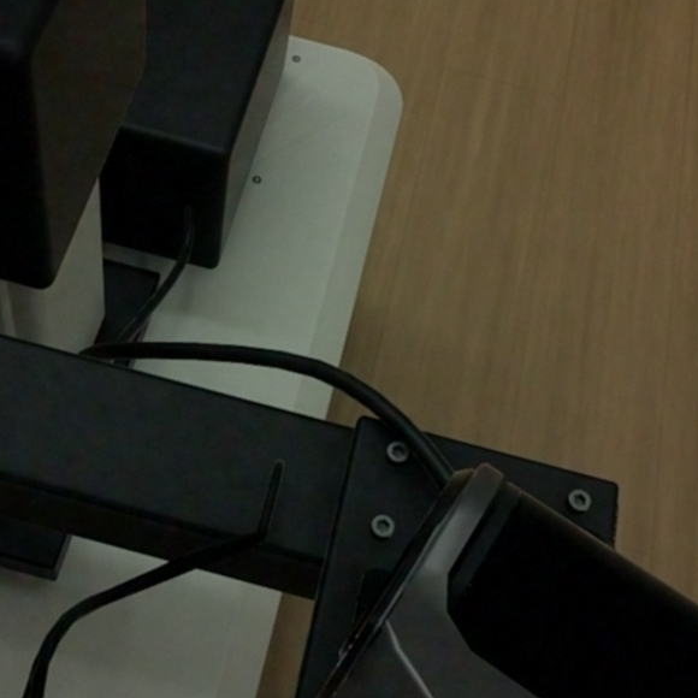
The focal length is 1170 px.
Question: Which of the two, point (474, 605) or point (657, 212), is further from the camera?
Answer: That would be point (657, 212).

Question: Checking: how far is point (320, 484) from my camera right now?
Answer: That's 17.8 in.

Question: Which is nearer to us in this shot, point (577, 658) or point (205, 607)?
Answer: Point (577, 658), I think.

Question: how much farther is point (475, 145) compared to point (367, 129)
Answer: 21.8 in.

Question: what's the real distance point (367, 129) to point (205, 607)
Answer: 19.0 in

